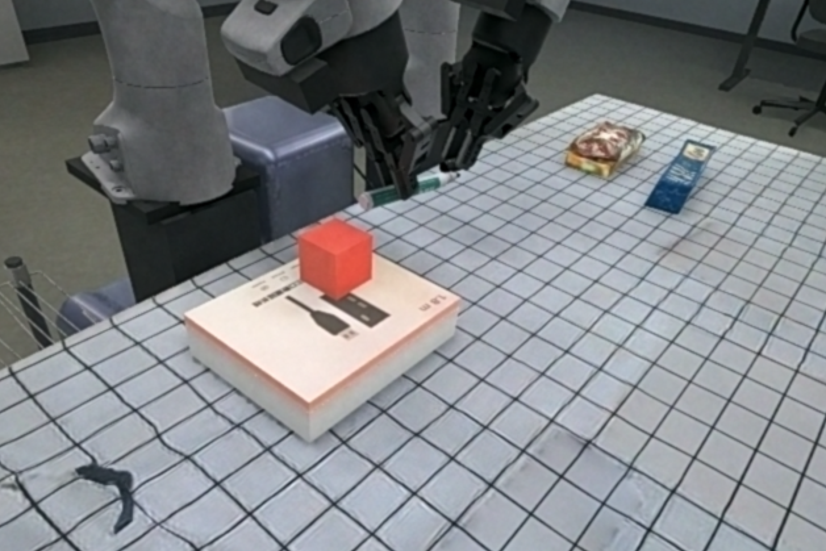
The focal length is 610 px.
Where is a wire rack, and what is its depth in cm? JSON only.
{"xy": [25, 289], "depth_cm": 91.2}
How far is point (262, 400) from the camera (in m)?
0.51
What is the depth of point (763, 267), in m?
0.78
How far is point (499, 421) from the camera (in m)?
0.53
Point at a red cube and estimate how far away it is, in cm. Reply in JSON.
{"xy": [330, 247], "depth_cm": 54.7}
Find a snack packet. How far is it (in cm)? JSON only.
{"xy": [601, 146], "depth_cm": 96.6}
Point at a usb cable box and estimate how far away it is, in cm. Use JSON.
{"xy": [251, 383], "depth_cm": 51.0}
